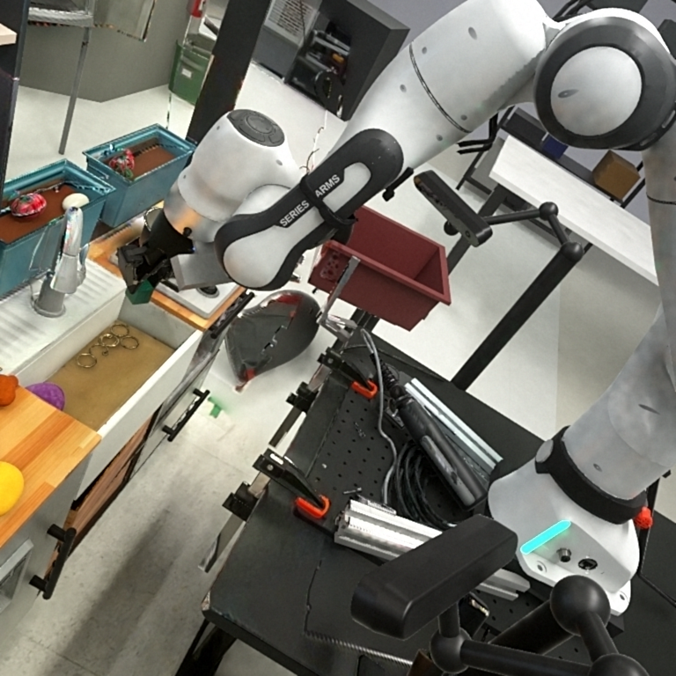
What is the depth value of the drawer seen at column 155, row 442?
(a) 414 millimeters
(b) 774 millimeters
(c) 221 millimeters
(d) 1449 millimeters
d
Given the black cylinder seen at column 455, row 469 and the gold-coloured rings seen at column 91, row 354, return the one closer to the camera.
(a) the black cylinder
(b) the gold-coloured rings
a
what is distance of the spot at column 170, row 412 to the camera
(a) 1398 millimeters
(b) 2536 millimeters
a
